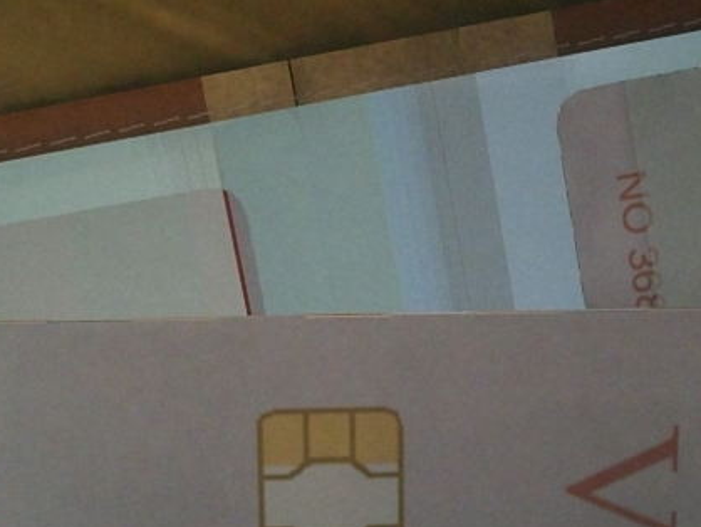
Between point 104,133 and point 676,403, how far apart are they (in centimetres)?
7.4

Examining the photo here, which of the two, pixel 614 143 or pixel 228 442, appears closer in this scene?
pixel 228 442

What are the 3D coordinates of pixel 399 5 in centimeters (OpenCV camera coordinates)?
(0.5, -2.6, 14.0)

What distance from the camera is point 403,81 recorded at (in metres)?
0.14

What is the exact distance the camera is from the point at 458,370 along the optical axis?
0.08 meters

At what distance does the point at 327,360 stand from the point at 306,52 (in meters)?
0.07

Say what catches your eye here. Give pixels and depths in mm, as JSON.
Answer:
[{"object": "white credit card", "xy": [617, 271], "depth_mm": 131}]

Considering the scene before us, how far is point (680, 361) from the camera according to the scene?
0.270 feet

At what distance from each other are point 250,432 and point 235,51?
0.07m

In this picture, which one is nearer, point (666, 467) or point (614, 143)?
point (666, 467)

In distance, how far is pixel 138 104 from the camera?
5.43 inches

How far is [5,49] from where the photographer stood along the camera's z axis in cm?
14.1

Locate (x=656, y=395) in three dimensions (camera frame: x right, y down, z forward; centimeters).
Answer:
(1.8, 0.8, 8.3)

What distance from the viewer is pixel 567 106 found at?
5.07 inches

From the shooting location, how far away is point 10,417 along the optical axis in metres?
0.08

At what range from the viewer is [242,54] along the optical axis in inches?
5.54

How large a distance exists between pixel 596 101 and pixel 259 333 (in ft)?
0.19
